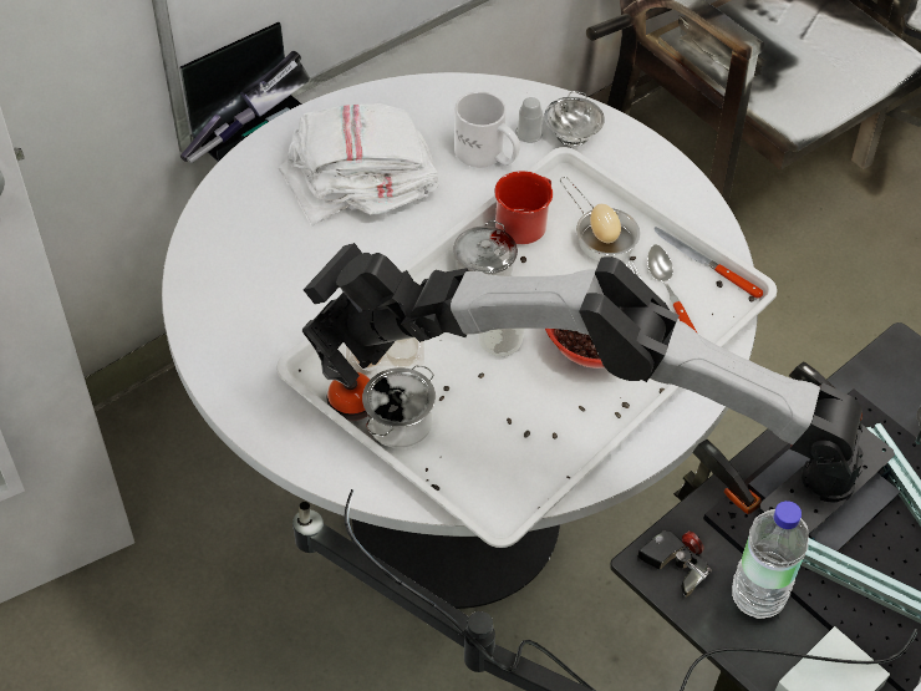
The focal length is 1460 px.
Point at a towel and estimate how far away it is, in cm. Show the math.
Position in the image: (398, 140)
Edges: (290, 144), (417, 135)
Size in pixels = sqrt((417 - 290)**2 + (144 - 135)**2) = 127 px
True size ~ 20.3 cm
Depth = focal length * true size / size in pixels = 1460 * 20.3 / 127 = 233.4 cm
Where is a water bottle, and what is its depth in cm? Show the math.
Position in the image: (764, 574)
Edges: (744, 548), (798, 569)
Size in pixels = sqrt((798 - 744)**2 + (569 - 548)**2) = 58 px
True size ~ 6.7 cm
Depth = focal length * true size / size in pixels = 1460 * 6.7 / 58 = 168.7 cm
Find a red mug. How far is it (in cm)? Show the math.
Position in the image: (519, 216)
Edges: (523, 170), (523, 244)
Size in pixels = 244 - 170 = 74 px
True size ~ 11.4 cm
Depth = focal length * true size / size in pixels = 1460 * 11.4 / 74 = 224.9 cm
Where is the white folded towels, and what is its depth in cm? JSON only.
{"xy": [371, 201], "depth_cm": 228.5}
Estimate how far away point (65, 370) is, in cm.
228.2
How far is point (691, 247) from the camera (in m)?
2.317
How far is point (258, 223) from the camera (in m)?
2.276
